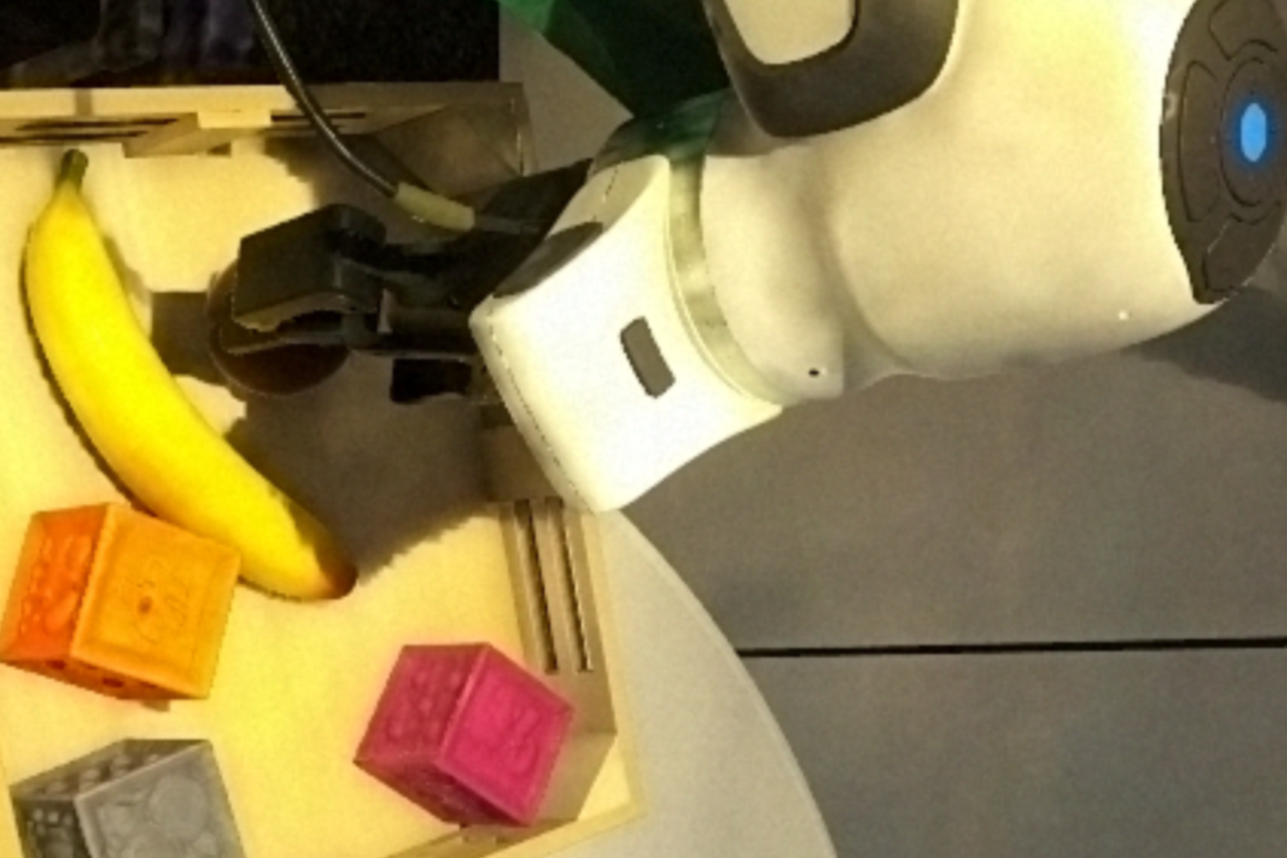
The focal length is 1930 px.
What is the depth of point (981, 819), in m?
1.314
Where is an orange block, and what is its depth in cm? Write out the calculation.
Location: (165, 591)
Edge pixels: (15, 572), (224, 630)
Span in pixels = √((224 - 15)² + (630 - 572)²) = 217 px
Physical span ≈ 7.4 cm
Depth = focal length × physical span / span in pixels = 1930 × 7.4 / 217 = 65.8 cm
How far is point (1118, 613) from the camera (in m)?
1.241
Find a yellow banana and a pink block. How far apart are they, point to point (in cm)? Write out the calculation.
Yellow banana: pixel (111, 400), depth ≈ 64.5 cm
Pink block: pixel (476, 713), depth ≈ 73.0 cm
Offset in the image plane ≈ 15.9 cm
Depth offset = 73.0 - 64.5 = 8.5 cm
Straight-line distance = √(offset in the image plane² + depth offset²) = √(15.9² + 8.5²) = 18.0 cm
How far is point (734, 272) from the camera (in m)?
0.493
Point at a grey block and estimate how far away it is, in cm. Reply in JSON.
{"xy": [111, 853], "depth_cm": 62.2}
